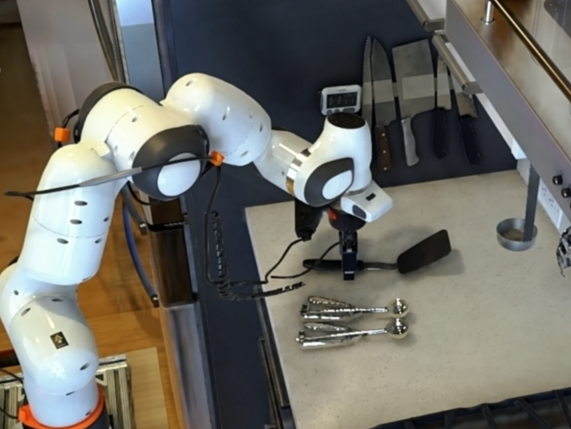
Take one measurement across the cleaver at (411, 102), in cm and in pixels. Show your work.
Real size ≈ 7.6 cm
Edge pixels: (399, 104), (434, 100)
Size in the image = √((434 - 399)² + (104 - 100)²) = 35 px
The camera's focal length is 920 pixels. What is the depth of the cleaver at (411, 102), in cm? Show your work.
Distance from the camera = focal length × real size / size in the image = 920 × 7.6 / 35 = 199.8 cm
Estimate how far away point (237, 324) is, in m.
2.227
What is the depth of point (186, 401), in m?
2.388
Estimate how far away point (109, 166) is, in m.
1.262
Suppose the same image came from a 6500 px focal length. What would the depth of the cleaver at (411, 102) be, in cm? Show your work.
Distance from the camera = focal length × real size / size in the image = 6500 × 7.6 / 35 = 1411.4 cm
